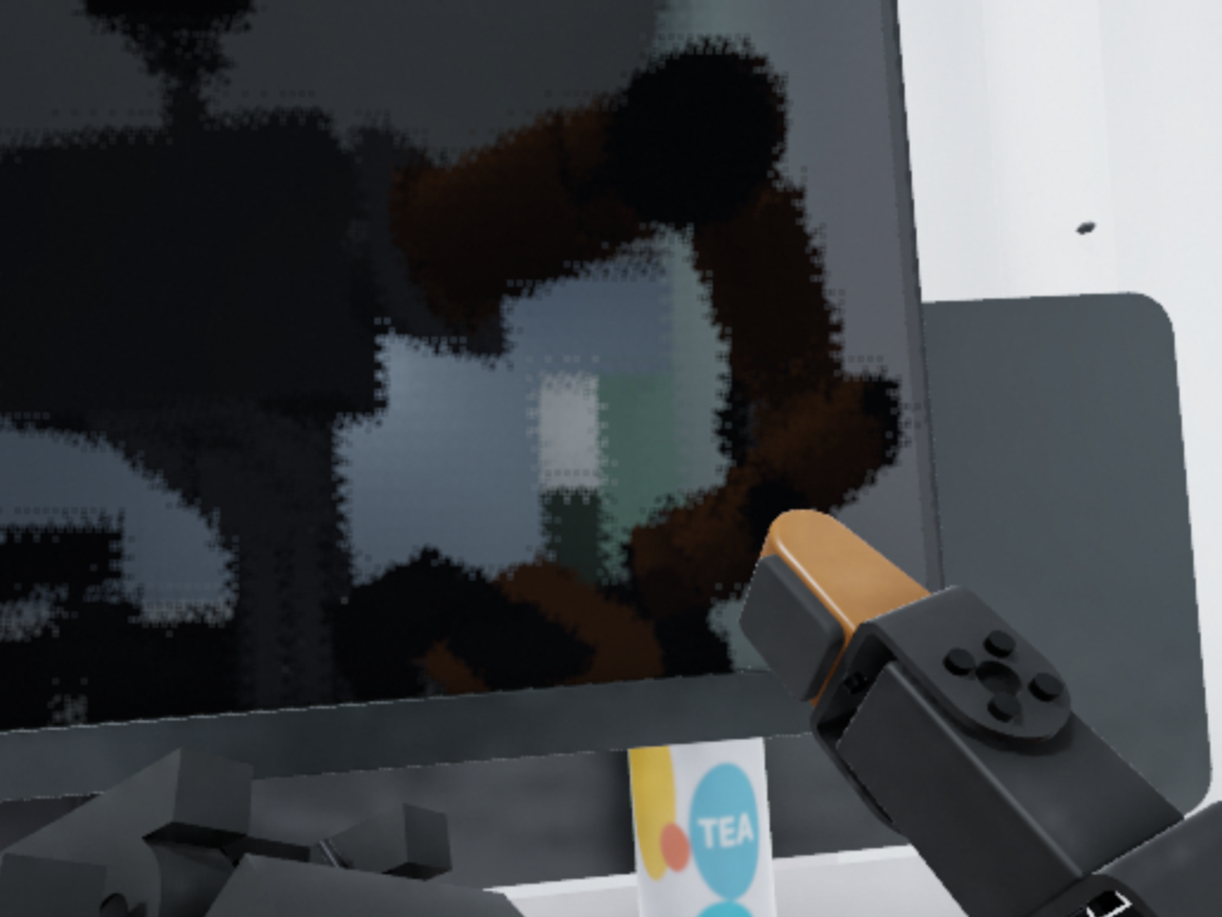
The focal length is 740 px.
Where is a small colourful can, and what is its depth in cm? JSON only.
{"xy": [723, 823], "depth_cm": 27.0}
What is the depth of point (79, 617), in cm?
20.6
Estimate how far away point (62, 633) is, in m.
0.206
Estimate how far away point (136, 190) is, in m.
0.210
